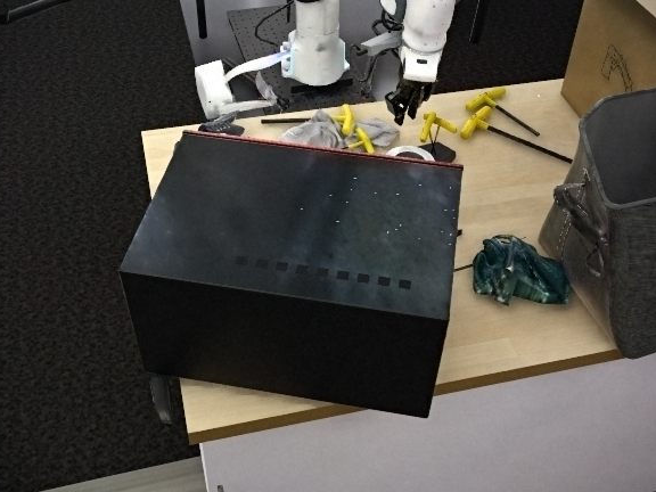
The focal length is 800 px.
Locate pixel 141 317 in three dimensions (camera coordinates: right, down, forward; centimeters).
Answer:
(-28.7, 11.0, 122.0)

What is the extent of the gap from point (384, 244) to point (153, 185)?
69.4cm

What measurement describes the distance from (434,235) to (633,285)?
371 millimetres

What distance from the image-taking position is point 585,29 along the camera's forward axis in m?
1.83

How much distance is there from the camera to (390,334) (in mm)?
1143

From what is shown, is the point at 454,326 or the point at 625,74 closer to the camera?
the point at 454,326

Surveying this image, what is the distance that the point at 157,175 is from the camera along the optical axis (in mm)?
1721

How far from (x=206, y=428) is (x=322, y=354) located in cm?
24.2

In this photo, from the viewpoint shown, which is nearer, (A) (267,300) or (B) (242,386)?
(A) (267,300)

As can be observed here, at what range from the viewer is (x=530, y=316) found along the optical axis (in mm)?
1478

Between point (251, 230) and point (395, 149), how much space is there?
18.27 inches

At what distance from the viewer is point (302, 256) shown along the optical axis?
1.17m

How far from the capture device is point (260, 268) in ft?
3.79

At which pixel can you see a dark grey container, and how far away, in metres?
(655, 290), 1.338 metres

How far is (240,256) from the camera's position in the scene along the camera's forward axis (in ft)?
3.84

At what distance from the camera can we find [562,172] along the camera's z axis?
177.6 centimetres

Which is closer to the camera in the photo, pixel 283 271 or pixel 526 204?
pixel 283 271

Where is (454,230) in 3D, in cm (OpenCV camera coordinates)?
(19.4, -2.3, 121.8)
